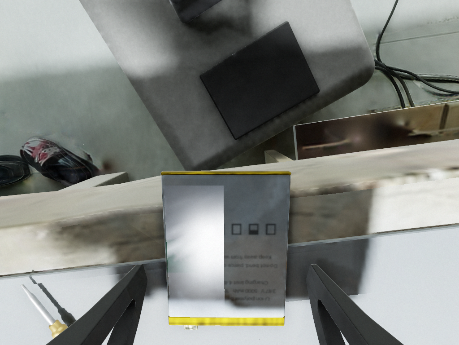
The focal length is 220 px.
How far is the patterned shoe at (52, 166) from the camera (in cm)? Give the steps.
Physical size ~ 8.9 cm
Opposite edges: (46, 176), (65, 151)
Size in pixels = sqrt((65 - 46)**2 + (176 - 151)**2) = 31 px
Distance from the camera = focal length * physical size / size in pixels = 220 * 8.9 / 31 = 63.2 cm
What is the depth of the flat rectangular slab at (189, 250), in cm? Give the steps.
Physical size ~ 3.0 cm
Opposite edges: (166, 250), (224, 250)
Size in pixels = 224 - 166 = 58 px
Distance from the camera = focal length * physical size / size in pixels = 220 * 3.0 / 58 = 11.4 cm
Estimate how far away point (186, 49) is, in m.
0.438
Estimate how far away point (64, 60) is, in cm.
62.7
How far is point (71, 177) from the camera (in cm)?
67.2
